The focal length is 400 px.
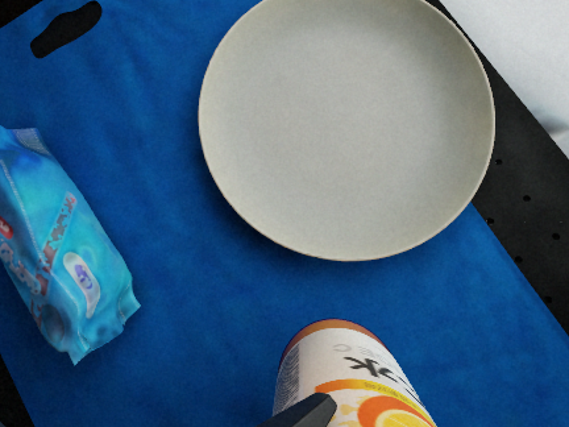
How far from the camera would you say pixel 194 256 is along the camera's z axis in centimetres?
30.7

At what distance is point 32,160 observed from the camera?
0.26 m

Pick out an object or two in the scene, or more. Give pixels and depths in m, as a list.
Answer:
- blue packet (20, 169): 0.245 m
- plate (314, 133): 0.299 m

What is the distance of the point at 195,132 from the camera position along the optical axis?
0.992 feet

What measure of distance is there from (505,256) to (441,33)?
0.16 m

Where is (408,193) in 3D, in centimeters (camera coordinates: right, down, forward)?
(8.6, -1.8, 29.9)

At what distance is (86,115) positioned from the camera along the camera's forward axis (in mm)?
303

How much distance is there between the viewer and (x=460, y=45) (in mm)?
275

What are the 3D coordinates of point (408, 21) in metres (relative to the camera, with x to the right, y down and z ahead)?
(0.091, -0.144, 0.285)

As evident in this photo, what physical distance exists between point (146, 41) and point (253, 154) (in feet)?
0.43

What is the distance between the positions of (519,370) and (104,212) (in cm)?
30.8

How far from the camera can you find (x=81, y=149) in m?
0.30

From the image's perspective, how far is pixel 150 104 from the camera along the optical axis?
0.30 meters

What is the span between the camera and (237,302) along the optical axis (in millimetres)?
307

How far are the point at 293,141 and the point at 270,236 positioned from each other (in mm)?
74
